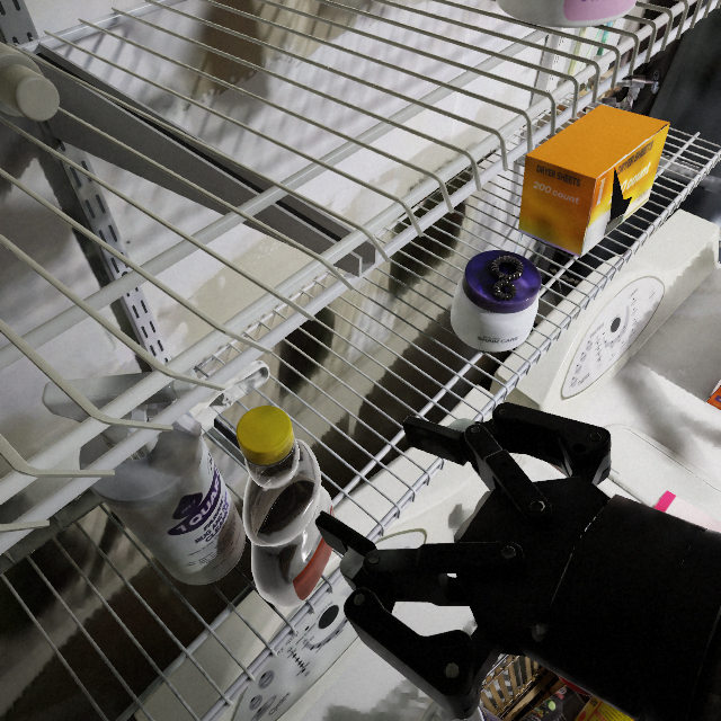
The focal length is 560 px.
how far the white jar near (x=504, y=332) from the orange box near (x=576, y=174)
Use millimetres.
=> 233 mm
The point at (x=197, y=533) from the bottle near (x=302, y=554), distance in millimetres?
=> 84 mm
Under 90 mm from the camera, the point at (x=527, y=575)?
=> No
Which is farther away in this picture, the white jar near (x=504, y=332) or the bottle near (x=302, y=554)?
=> The white jar
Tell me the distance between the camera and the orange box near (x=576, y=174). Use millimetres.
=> 712 mm
